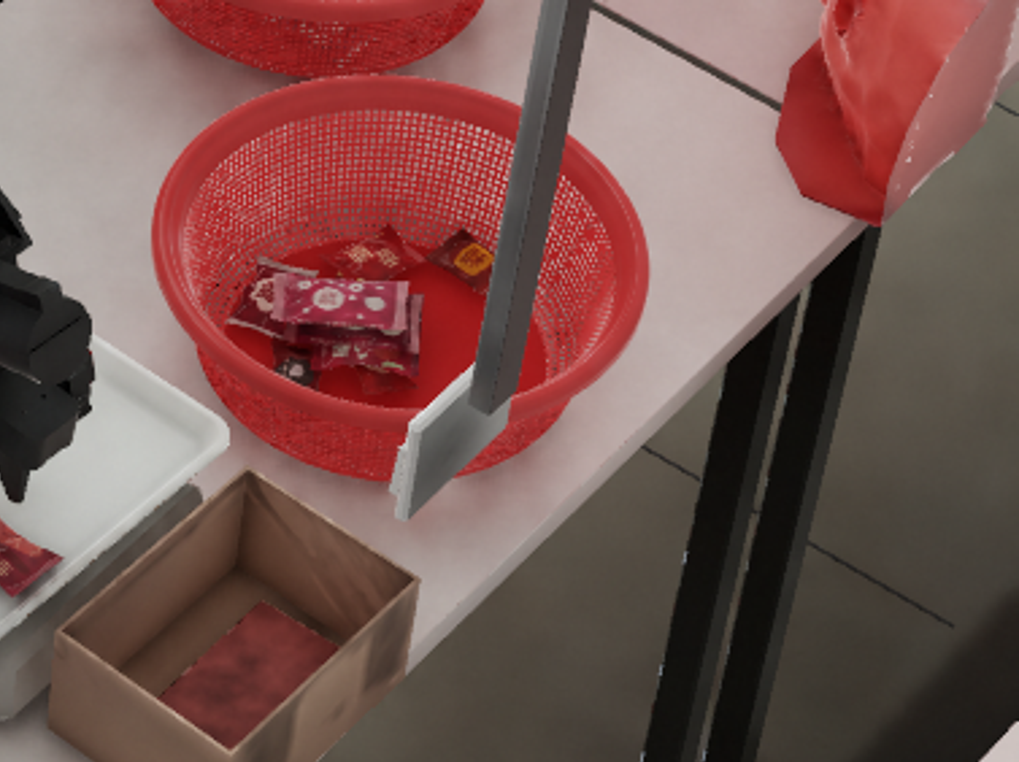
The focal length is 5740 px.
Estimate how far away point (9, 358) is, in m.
3.61
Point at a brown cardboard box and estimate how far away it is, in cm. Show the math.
Location: (206, 601)
Opposite edges: (143, 557), (326, 751)
Span in pixels = √((326 - 143)² + (751 - 557)²) = 267 px
True span ≈ 17.7 cm
Depth = focal length · true span / span in pixels = 5740 · 17.7 / 267 = 380.5 cm
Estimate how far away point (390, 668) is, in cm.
384.5
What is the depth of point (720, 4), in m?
4.34
